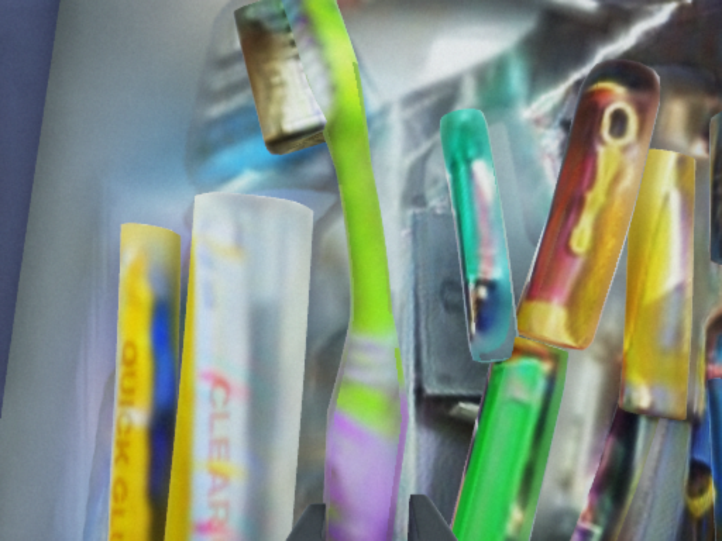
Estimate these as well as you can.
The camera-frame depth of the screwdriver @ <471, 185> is 0.164 m.
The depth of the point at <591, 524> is 0.169 m.
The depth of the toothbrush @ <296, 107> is 0.109 m.
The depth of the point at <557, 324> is 0.157 m.
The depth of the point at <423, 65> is 0.184 m.
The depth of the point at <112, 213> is 0.173 m.
